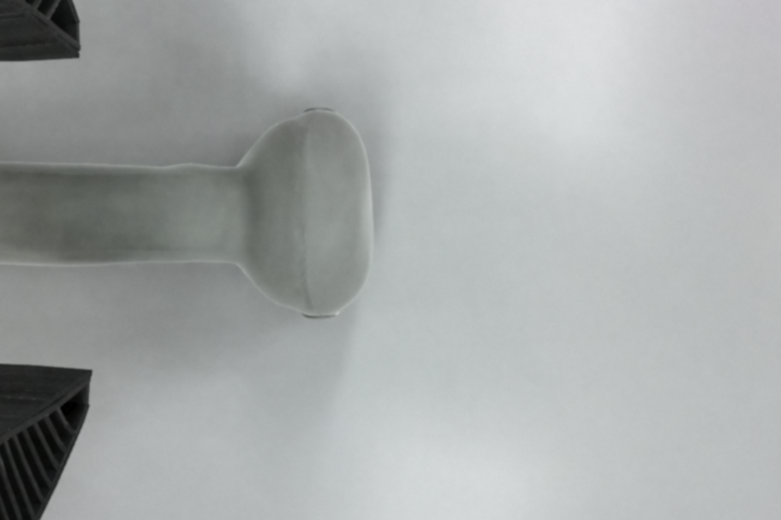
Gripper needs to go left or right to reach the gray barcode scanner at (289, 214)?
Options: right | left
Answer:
right
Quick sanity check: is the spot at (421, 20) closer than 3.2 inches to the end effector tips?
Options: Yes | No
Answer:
No
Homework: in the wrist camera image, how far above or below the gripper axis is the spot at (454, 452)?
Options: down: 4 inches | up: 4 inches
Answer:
down: 4 inches
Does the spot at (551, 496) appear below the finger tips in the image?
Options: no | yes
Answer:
yes
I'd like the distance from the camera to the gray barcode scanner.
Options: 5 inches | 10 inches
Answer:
10 inches
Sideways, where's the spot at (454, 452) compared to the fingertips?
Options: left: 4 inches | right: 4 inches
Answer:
right: 4 inches
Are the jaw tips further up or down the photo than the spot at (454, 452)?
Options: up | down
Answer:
up
